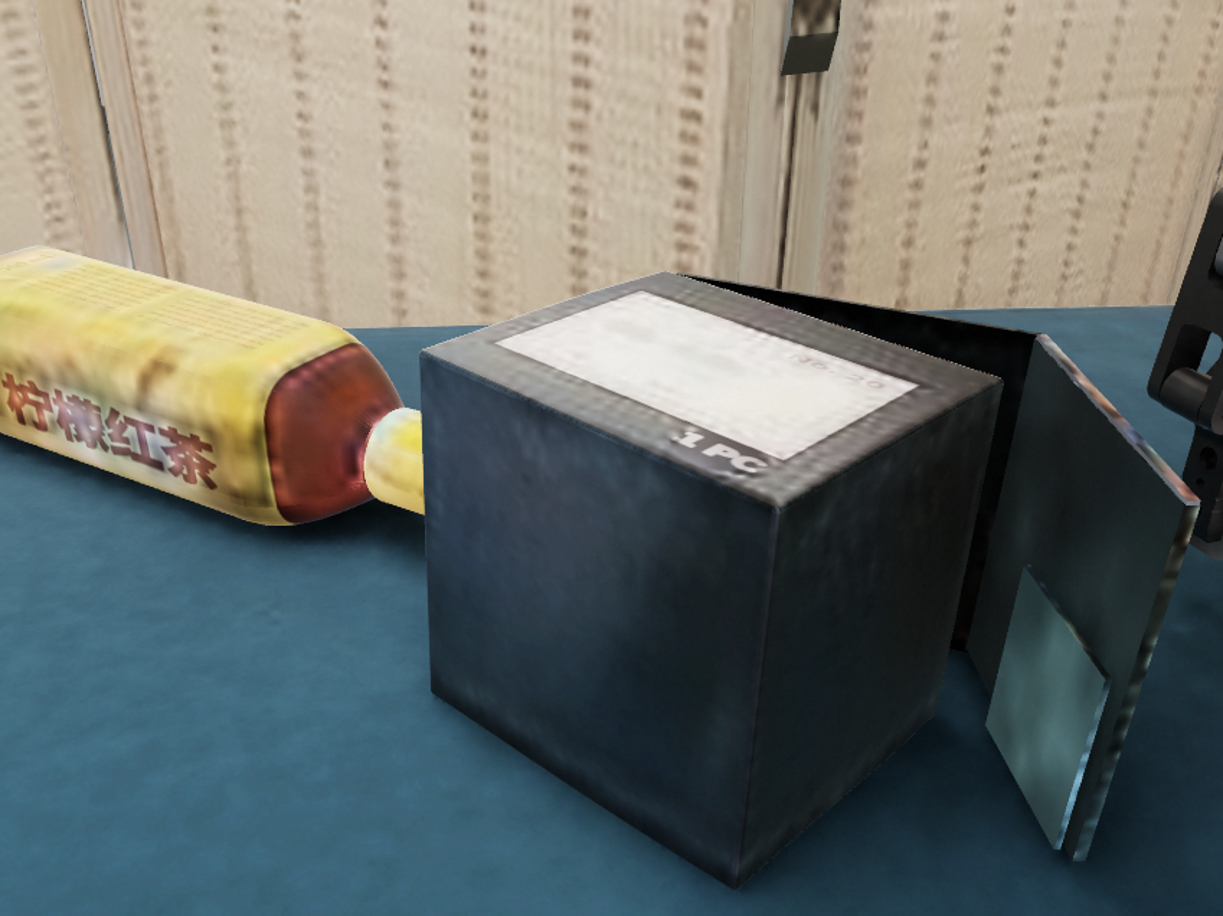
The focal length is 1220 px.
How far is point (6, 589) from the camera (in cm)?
35.6
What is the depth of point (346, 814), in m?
0.28
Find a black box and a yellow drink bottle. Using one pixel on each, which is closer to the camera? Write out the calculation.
Black box: at (631, 481), depth ~ 24.1 cm
Yellow drink bottle: at (149, 418), depth ~ 37.9 cm
Depths: 24.1 < 37.9
Closer to the camera: black box
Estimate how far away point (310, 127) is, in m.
0.68
